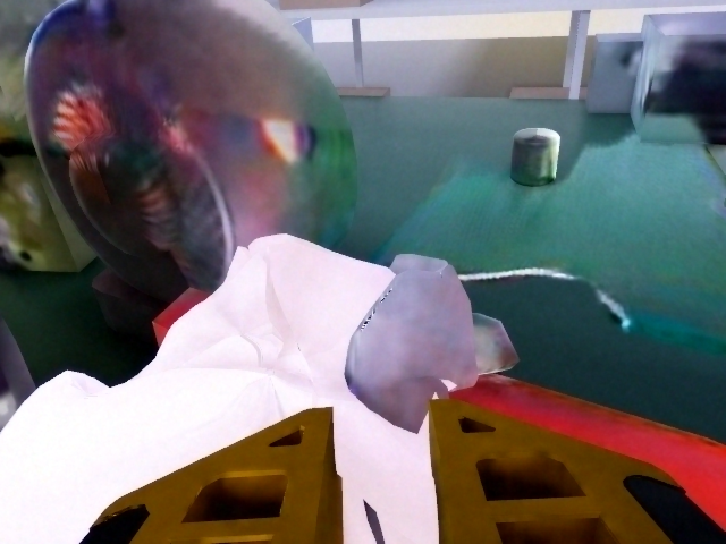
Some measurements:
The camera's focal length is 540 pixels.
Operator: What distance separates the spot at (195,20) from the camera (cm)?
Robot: Somewhere near 29.7 centimeters.
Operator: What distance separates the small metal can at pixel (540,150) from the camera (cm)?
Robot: Somewhere near 61.5 centimeters.
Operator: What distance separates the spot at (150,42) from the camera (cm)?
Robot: Somewhere near 29.6 centimeters.
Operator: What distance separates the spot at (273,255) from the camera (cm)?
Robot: Somewhere near 12.3 centimeters.
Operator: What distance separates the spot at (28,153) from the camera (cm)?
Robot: Somewhere near 47.9 centimeters.
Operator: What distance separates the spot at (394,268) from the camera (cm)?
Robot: Somewhere near 14.4 centimeters.
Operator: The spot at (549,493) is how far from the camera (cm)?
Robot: 6.9 centimeters from the camera.
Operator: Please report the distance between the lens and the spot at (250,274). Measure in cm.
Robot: That's 12.5 centimeters.
